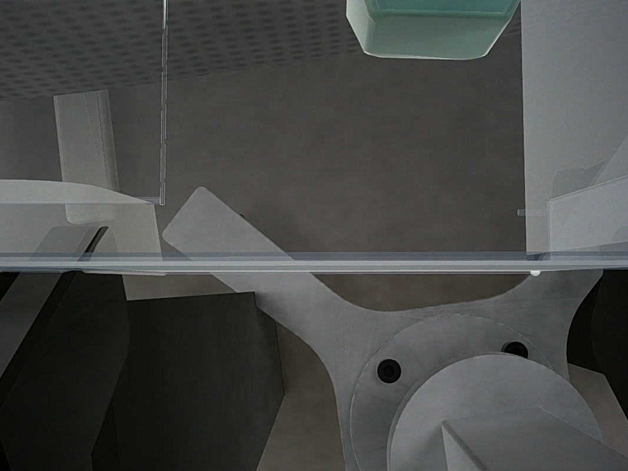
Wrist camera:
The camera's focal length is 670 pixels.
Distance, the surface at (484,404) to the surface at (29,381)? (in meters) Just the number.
0.498
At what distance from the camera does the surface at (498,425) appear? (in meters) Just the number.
0.476
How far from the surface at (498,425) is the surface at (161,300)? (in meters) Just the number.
0.287
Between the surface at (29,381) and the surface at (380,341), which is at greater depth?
surface at (380,341)
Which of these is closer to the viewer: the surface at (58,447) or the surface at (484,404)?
surface at (58,447)
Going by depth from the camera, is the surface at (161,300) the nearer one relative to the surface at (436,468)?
yes
